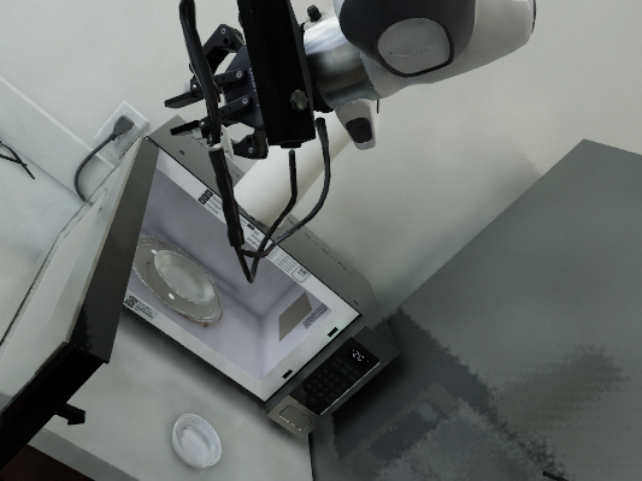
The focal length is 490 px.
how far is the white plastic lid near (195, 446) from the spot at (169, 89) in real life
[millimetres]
Straight line: 732 mm.
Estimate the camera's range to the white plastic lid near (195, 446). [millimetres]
Close to 786 mm.
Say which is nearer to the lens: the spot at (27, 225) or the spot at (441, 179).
The spot at (27, 225) is closer to the camera.
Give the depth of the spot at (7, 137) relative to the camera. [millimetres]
Roughly 1043 mm.
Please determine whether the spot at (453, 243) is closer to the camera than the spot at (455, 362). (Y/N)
N
